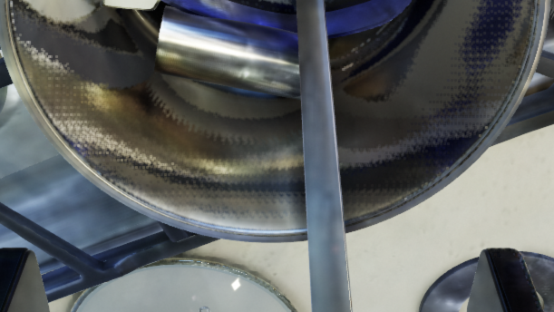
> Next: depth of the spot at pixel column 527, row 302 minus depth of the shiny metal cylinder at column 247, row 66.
Around -188 millimetres, I think.
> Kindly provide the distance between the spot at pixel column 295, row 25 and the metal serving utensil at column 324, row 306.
That's roughly 127 millimetres.
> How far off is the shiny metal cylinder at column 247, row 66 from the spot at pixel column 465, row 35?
That's roughly 92 millimetres.
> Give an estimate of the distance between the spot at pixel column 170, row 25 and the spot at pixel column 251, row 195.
Somewhere around 81 millimetres.
